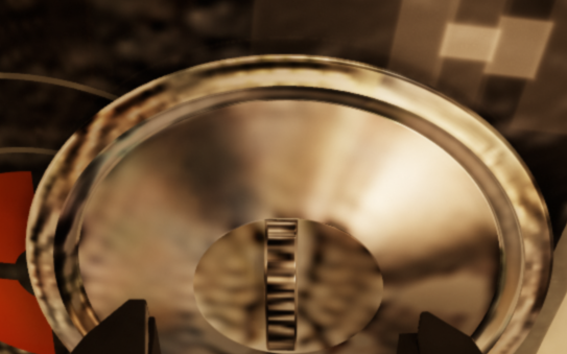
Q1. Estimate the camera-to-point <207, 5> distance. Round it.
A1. ~0.11 metres

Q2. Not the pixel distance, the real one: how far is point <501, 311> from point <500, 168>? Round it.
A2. ~0.04 metres

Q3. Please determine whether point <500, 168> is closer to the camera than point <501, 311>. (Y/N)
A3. Y

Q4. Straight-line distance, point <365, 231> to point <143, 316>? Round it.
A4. ~0.04 metres

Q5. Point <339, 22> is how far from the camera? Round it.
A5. ~0.11 metres

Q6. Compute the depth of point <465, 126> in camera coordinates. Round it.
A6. ~0.11 metres

